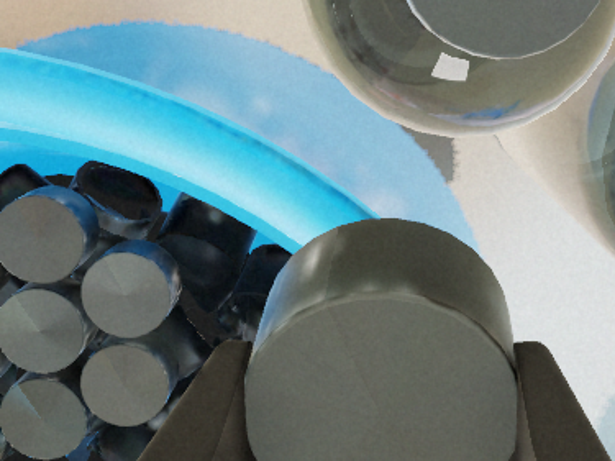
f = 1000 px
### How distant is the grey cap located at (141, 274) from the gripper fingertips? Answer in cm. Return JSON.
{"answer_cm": 21.8}

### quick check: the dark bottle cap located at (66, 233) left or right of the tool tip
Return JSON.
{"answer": "left"}

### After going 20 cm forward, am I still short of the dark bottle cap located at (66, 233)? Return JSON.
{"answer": false}

